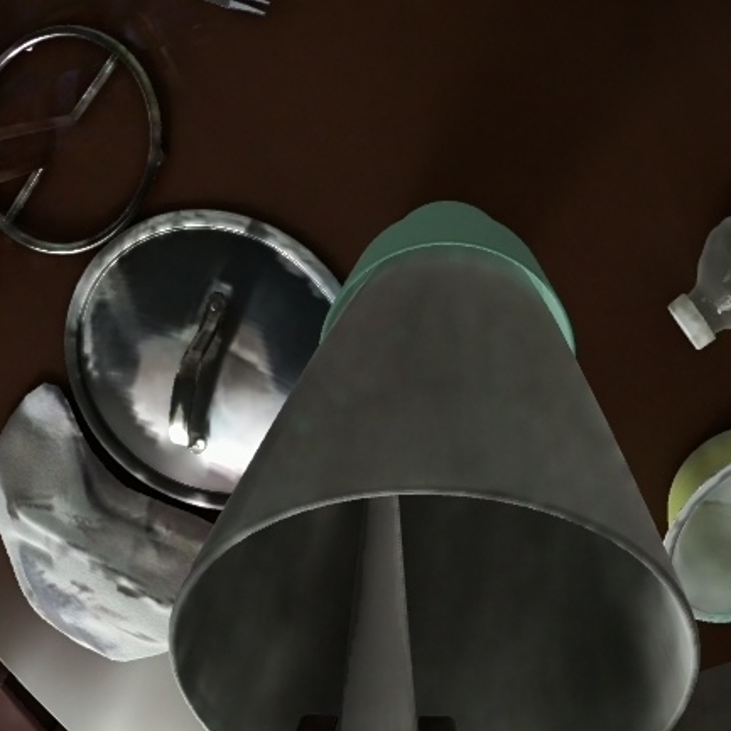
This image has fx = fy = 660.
Question: From the white dish located at (714, 537), how far is the spot at (419, 367)? In centimetres, please. Answer in JSON.
Answer: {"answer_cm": 34.3}

Question: what's the real distance the white cloth located at (119, 576) to the spot at (86, 308)
In centimetres, please. Answer in JSON.
Answer: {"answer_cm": 17.8}

Question: The spot at (508, 598) is how far from the camera? In centimetres, please. Answer in JSON.
Answer: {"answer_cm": 16.8}

Question: Hey, which is nearer the camera, the spot at (276, 682) or the white cloth located at (119, 576)? Answer in JSON.
Answer: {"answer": "spot at (276, 682)"}

Question: Find the distance between the white dish located at (714, 537) and the camera. In centimetres, please. Answer in JSON.
Answer: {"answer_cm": 36.5}

